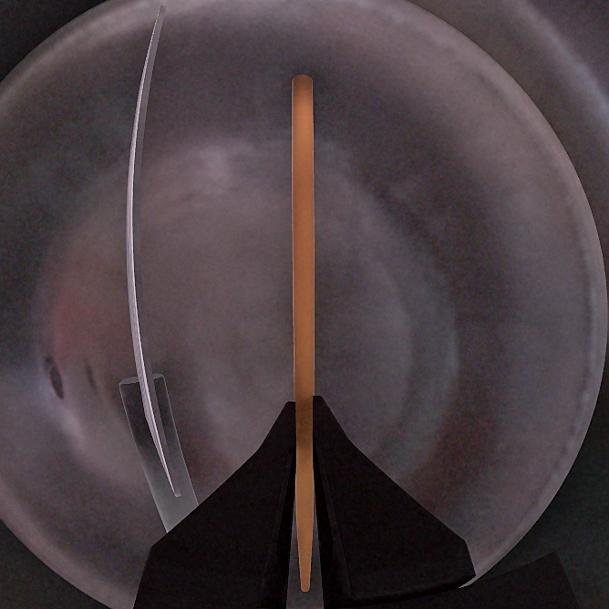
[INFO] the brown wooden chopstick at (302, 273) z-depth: 3.9 in.
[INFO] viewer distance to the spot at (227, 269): 5.8 in.
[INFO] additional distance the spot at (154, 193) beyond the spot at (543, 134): 2.7 in.
